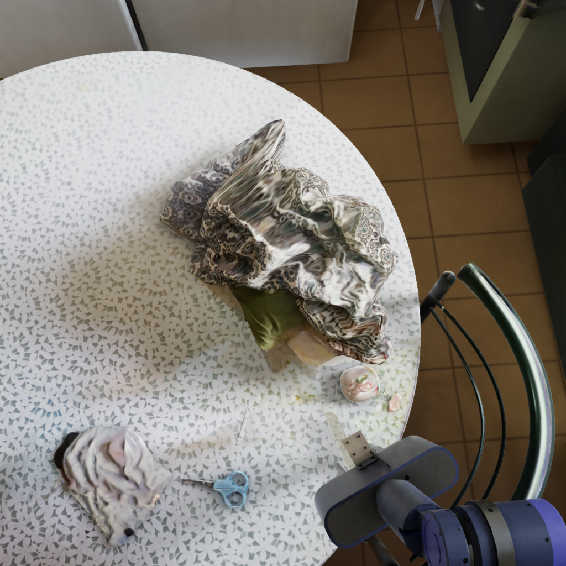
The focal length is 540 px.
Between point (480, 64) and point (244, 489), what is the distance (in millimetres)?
1300

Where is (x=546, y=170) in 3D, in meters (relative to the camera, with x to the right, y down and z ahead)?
(0.699, -0.298, 1.418)

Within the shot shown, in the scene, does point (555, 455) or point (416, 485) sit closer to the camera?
point (416, 485)

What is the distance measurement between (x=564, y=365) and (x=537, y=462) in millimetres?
813

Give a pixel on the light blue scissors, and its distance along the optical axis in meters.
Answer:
(225, 483), 0.779 meters

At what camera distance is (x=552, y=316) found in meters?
1.444

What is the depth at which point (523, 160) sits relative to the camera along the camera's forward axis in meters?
1.777

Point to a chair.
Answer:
(538, 413)

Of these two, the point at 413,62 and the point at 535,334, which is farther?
the point at 413,62

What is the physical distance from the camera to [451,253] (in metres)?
1.677

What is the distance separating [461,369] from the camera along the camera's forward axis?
156.1 cm

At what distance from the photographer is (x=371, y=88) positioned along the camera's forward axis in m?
1.877

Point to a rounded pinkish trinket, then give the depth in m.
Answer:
(365, 382), 0.797 m

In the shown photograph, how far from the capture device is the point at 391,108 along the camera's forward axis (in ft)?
6.069

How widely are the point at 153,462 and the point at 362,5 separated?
1836mm

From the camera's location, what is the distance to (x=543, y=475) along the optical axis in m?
0.692

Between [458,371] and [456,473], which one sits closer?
[456,473]

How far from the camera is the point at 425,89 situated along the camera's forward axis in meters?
1.872

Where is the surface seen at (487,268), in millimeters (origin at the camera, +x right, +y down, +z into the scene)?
(633, -44, 1658)

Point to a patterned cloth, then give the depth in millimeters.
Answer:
(233,231), 721 millimeters

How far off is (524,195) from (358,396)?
1048 millimetres
